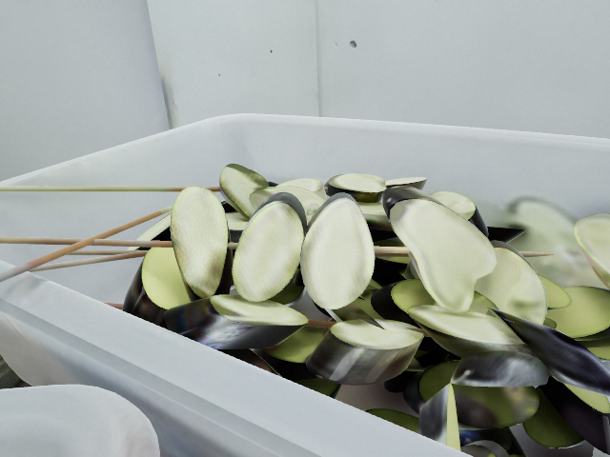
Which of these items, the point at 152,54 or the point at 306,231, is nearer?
the point at 306,231

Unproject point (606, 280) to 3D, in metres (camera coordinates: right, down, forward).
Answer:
(0.138, 0.024, 0.228)

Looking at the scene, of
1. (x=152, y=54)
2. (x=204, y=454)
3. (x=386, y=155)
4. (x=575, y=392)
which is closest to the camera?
(x=204, y=454)

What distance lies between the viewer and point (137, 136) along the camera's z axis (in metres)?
1.406

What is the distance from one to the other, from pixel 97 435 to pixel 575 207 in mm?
249

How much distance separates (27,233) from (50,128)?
1.351 metres

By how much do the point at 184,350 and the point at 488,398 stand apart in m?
0.123

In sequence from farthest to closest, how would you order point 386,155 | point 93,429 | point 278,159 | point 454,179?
point 278,159
point 386,155
point 454,179
point 93,429

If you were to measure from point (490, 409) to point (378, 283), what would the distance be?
0.070 metres

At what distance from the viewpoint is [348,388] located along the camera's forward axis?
0.754 feet

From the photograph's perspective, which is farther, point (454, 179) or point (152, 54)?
point (152, 54)

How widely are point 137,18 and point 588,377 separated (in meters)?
1.358

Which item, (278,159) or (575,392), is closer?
(575,392)

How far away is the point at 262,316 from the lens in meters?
0.179

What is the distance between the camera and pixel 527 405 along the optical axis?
6.95 inches

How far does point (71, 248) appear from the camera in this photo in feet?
0.581

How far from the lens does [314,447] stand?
0.091m

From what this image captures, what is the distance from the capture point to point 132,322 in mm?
129

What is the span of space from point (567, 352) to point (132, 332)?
13.5 centimetres

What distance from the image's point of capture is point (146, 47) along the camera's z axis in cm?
129.7

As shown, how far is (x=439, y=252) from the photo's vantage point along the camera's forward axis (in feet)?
0.664

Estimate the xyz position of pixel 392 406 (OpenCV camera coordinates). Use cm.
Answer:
(3.8, 7.8, 21.8)

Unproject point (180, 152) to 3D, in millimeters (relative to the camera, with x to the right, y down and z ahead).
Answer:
(-85, -52, 339)
